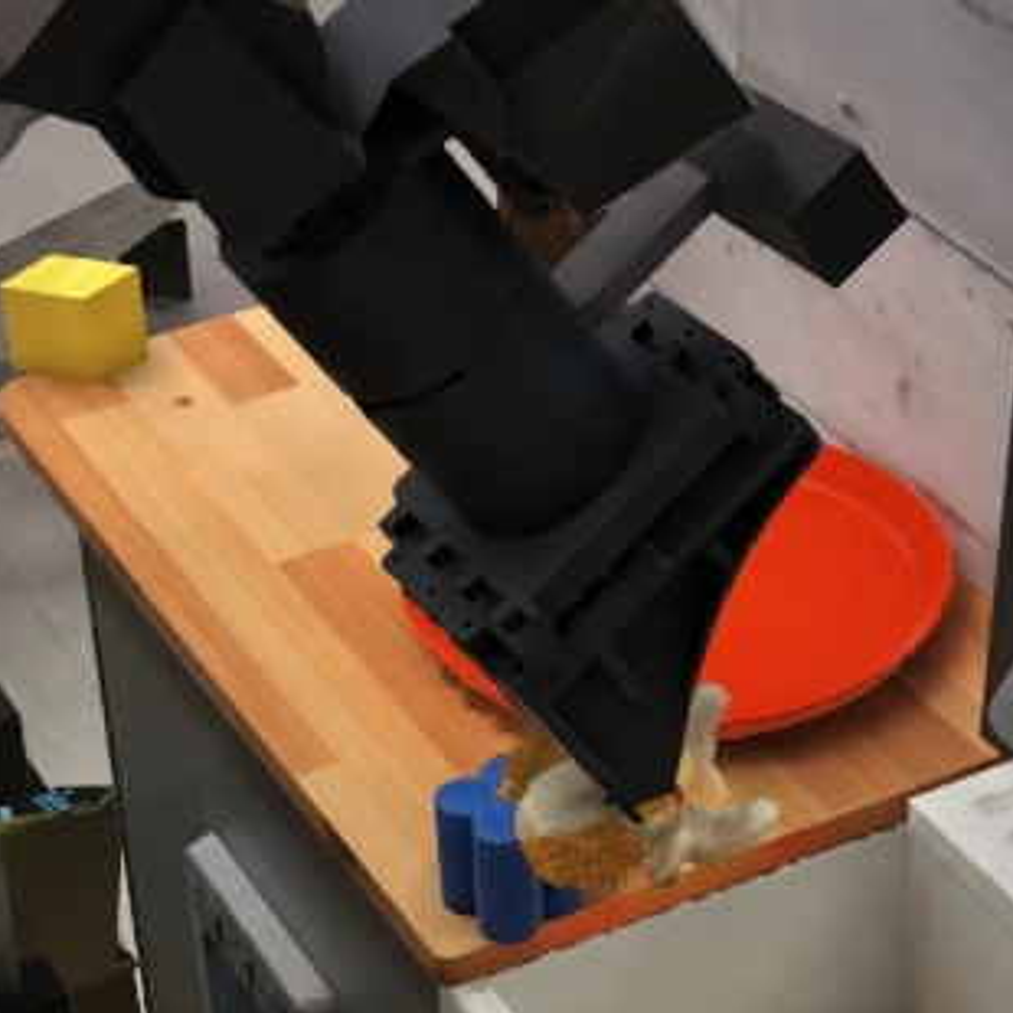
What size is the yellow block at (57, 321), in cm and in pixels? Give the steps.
Physical size ≈ 5.3 cm
Endpoints: (6, 328), (143, 311)
Apparent size = √((143 - 6)² + (328 - 311)²) = 138 px
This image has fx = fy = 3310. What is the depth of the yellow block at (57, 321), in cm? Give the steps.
Depth = focal length · physical size / apparent size = 3310 · 5.3 / 138 = 127.1 cm
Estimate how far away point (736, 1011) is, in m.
1.05
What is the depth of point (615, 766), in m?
0.86
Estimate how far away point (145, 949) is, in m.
1.37
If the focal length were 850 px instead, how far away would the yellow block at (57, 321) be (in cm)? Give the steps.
Depth = focal length · physical size / apparent size = 850 · 5.3 / 138 = 32.6 cm
